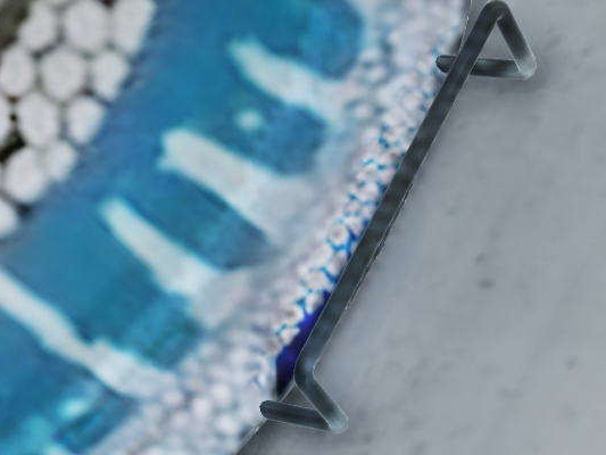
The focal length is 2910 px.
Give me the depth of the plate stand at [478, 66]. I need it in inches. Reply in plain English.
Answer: Close to 24.2 inches.
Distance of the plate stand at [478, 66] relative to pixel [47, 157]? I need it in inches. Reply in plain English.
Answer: They're about 3.7 inches apart.
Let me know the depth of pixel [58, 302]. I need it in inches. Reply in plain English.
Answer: Pixel [58, 302] sits about 23.6 inches away.
